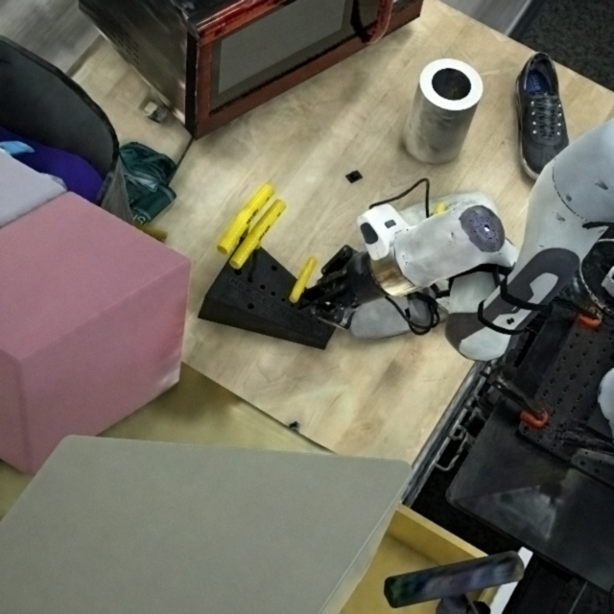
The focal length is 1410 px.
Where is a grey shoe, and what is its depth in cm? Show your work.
Position in the image: (541, 128)
Endpoints: (517, 119), (563, 112)
Span in pixels = √((563 - 517)² + (119 - 112)²) = 47 px
Physical span ≈ 8.1 cm
Distance from the camera = focal length · physical span / span in pixels = 1410 · 8.1 / 47 = 243.0 cm
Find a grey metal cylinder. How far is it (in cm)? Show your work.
Position in the image: (443, 130)
Endpoints: (425, 163), (459, 60)
Span in pixels = √((459 - 425)² + (163 - 60)²) = 108 px
Physical span ≈ 18.1 cm
Distance from the camera = focal length · physical span / span in pixels = 1410 · 18.1 / 108 = 236.3 cm
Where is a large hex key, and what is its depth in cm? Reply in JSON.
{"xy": [253, 238], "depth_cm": 199.7}
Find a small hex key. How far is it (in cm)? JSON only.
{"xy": [296, 293], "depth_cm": 203.8}
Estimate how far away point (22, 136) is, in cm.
211.8
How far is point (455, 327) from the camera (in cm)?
190.6
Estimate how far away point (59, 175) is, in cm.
198.9
